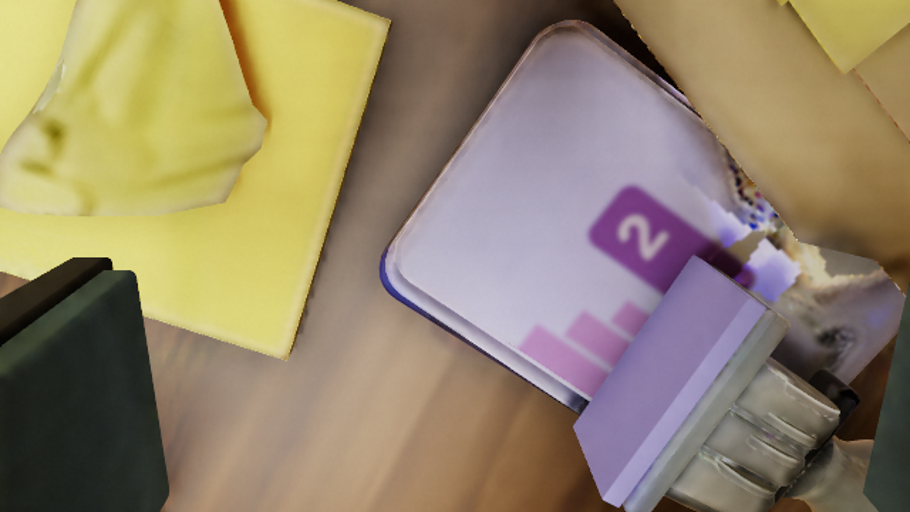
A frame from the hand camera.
the hand stamp at (711, 433) side relative to gripper (left/right) - right
the hand stamp at (711, 433) forward distance from tips along the gripper's pointing direction - 42 mm
remaining stroke from the jaw tips to the small crumpled yellow paper at (182, 127) - 65 mm
tool-frame planar fingertip move to the small crumpled yellow paper at (182, 127) - 59 mm left, then 19 mm up
in-plane offset from the gripper's centerline to the spot at pixel (767, 205) - 56 mm right, then 3 mm up
fingertip-to-spot at pixel (583, 297) distance - 71 mm
gripper tip distance to the spot at pixel (157, 145) - 90 mm
